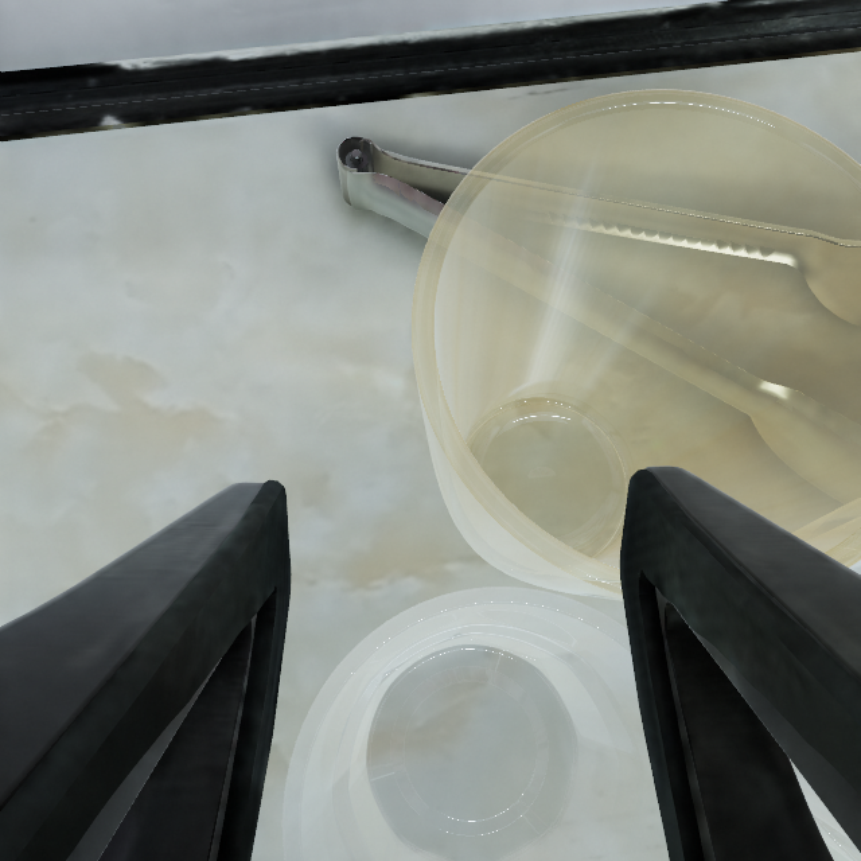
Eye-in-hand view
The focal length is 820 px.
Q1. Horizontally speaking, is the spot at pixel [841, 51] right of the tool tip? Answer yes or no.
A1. Yes

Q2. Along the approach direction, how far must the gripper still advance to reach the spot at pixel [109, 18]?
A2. 26.2 cm

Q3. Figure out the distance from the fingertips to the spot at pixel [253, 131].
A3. 24.3 cm

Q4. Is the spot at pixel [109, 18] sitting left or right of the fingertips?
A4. Left

